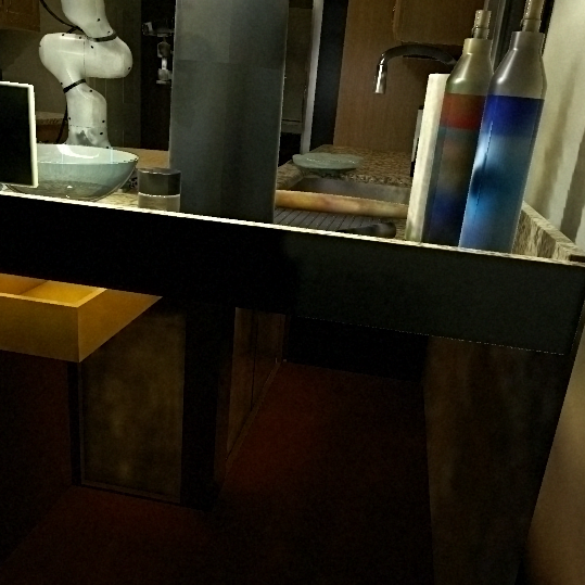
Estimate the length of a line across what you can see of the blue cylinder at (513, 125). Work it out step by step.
Actual size ~ 6.6 cm
Edges: (482, 119), (538, 131)
Size in pixels = sqrt((538 - 482)**2 + (131 - 119)**2) = 57 px
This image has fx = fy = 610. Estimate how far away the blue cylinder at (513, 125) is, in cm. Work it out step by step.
Depth = focal length * actual size / size in pixels = 610 * 6.6 / 57 = 70.6 cm
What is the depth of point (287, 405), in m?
2.179
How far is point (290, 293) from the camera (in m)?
0.734
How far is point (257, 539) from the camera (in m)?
1.516
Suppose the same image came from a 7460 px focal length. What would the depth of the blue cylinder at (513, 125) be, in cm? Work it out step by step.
Depth = focal length * actual size / size in pixels = 7460 * 6.6 / 57 = 863.8 cm
